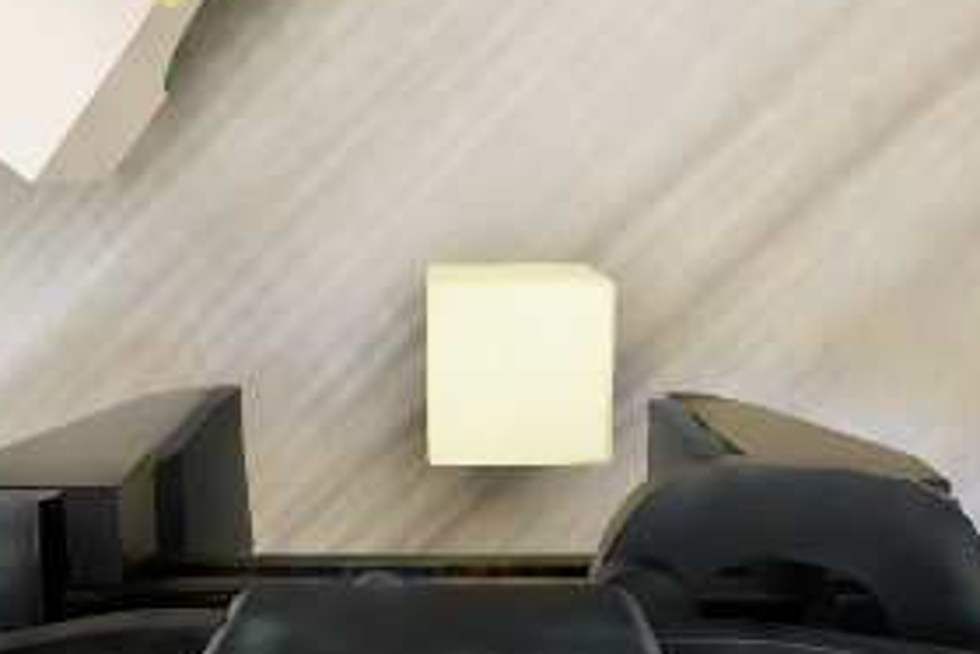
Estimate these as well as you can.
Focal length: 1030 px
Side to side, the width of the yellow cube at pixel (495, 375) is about one inch.
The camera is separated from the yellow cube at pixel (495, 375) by six inches.
